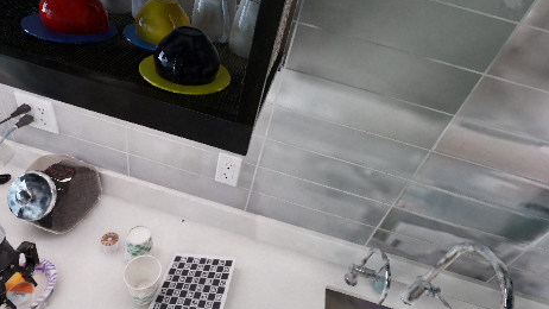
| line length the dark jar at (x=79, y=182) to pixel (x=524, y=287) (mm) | 1400 |
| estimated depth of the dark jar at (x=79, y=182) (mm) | 864 |
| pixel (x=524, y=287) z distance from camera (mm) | 997 |
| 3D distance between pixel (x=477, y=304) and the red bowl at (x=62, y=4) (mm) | 1380 |
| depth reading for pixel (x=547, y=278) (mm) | 958 |
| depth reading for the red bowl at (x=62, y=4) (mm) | 421 |
